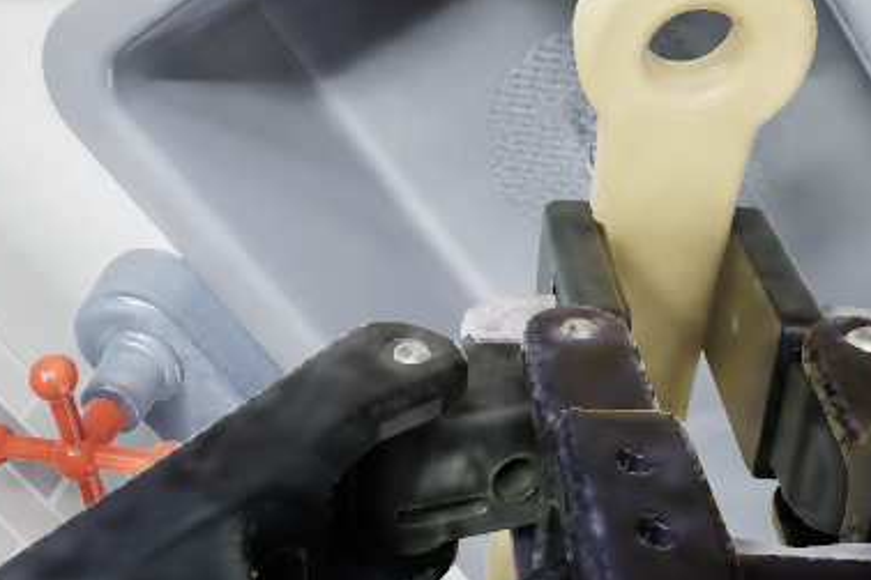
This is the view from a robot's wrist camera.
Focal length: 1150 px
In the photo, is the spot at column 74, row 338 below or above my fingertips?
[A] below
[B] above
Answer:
[A] below
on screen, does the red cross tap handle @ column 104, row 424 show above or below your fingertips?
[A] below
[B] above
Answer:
[A] below
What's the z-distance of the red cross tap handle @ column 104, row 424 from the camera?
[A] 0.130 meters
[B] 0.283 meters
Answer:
[B] 0.283 meters
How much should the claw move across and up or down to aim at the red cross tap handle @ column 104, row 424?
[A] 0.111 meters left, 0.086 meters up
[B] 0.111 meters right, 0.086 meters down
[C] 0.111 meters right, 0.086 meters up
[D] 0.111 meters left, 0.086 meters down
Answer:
[D] 0.111 meters left, 0.086 meters down
